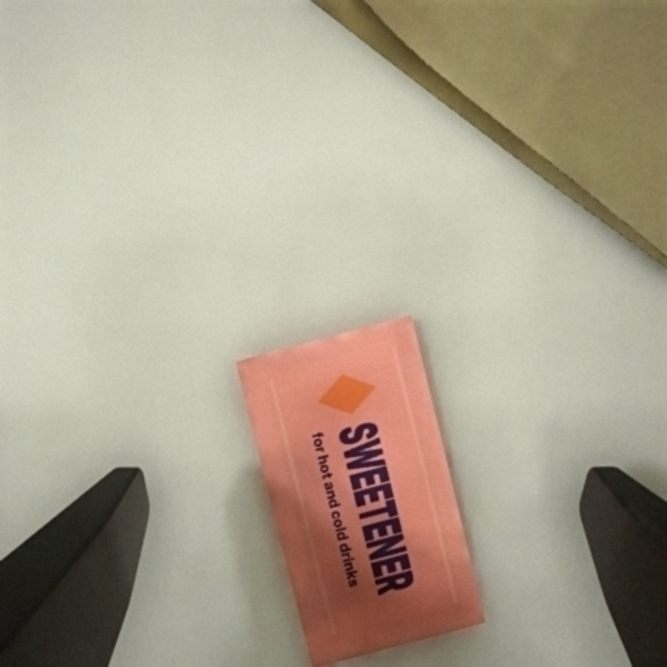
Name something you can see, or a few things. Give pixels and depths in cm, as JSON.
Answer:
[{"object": "pink packet", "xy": [396, 567], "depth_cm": 11.5}]

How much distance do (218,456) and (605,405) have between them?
79 millimetres

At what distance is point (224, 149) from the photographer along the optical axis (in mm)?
123

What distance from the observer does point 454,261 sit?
4.77 inches

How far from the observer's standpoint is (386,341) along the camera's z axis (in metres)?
0.12

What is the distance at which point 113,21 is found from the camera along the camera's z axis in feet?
0.41

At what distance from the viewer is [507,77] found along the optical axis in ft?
0.39

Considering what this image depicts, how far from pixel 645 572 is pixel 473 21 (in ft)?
0.35

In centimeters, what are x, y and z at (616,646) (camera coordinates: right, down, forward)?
(5.7, 6.2, 11.7)

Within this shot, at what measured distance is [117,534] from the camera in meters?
0.09

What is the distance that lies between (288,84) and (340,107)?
12 mm

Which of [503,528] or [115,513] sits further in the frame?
[503,528]

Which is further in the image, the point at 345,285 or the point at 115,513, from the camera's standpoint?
the point at 345,285

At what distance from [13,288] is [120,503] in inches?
2.35

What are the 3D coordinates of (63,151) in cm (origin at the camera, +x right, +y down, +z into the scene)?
(-5.6, -3.8, 12.3)

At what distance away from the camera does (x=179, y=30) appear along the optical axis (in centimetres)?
12.4

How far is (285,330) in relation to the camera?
4.75 inches
